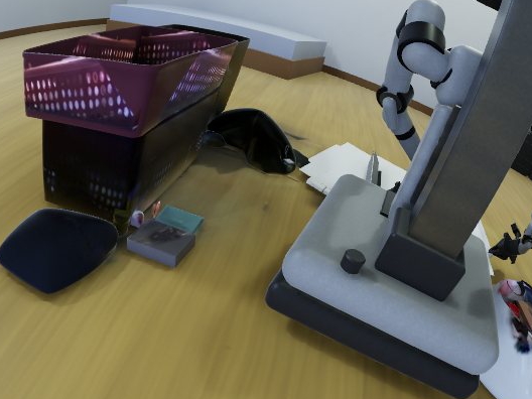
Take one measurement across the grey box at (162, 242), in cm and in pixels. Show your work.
Actual size ≈ 13.9 cm
Endpoints: (134, 231), (188, 252)
Apparent size = √((188 - 134)² + (252 - 231)²) = 58 px
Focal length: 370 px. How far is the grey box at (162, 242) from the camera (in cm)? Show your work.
Distance from the camera = focal length × actual size / apparent size = 370 × 13.9 / 58 = 88.7 cm
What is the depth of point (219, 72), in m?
0.988
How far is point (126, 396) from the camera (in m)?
0.563
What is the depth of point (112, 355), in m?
0.617
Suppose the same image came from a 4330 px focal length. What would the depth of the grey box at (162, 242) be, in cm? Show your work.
Distance from the camera = focal length × actual size / apparent size = 4330 × 13.9 / 58 = 1037.7 cm
